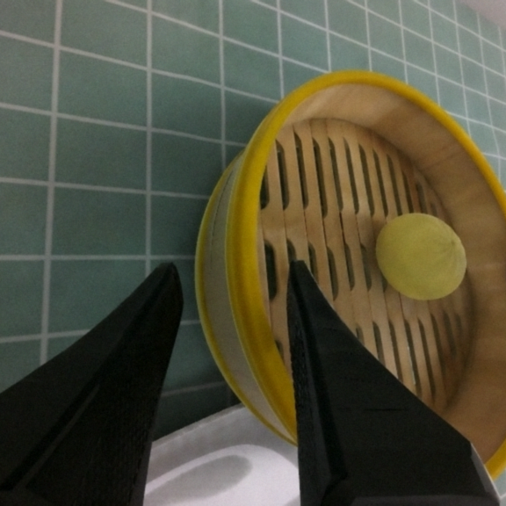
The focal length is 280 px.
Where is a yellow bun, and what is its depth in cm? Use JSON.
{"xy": [425, 260], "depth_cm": 14.9}
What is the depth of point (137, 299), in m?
0.077
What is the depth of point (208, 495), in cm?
15.6
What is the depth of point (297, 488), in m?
0.178
